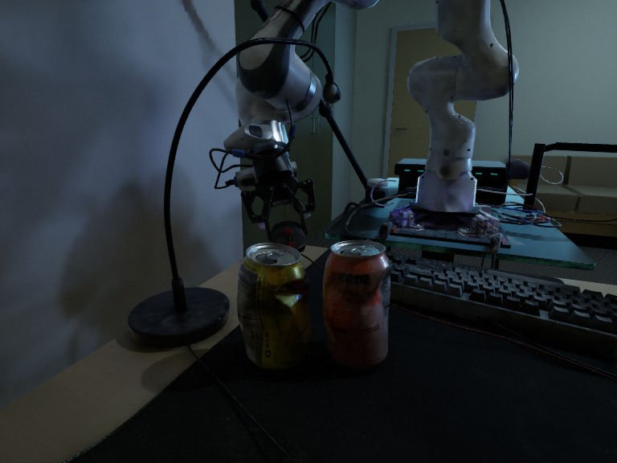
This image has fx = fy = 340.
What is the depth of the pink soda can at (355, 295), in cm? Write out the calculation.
True span ≈ 13.0 cm
Edge pixels: (353, 369), (358, 240)
Apparent span = √((358 − 353)² + (369 − 240)²) = 129 px
Distance from the camera = focal length × true span ÷ apparent span = 340 × 13.0 ÷ 129 = 34.3 cm
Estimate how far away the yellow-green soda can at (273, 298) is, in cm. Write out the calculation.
True span ≈ 12.8 cm
Edge pixels: (272, 242), (275, 372)
Apparent span = √((275 − 272)² + (372 − 242)²) = 130 px
Distance from the camera = focal length × true span ÷ apparent span = 340 × 12.8 ÷ 130 = 33.5 cm
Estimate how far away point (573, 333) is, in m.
0.374
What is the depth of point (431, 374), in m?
0.336
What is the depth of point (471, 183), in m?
0.889
